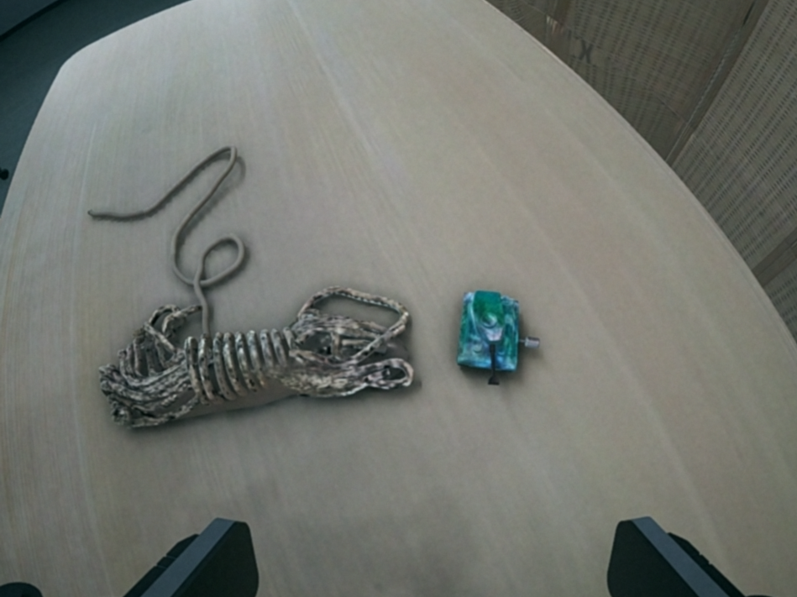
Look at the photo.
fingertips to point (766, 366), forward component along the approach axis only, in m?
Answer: Approx. 0.172 m.
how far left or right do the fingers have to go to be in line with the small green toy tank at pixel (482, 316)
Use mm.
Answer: 29 mm right.
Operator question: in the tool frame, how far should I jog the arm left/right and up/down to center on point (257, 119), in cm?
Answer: 16.7 cm left; 22.9 cm up.
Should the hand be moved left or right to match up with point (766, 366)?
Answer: Right.
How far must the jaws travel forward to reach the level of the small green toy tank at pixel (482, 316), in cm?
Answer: Approx. 15.2 cm.
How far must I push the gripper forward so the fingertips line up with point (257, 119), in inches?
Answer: Approx. 10.8 in.
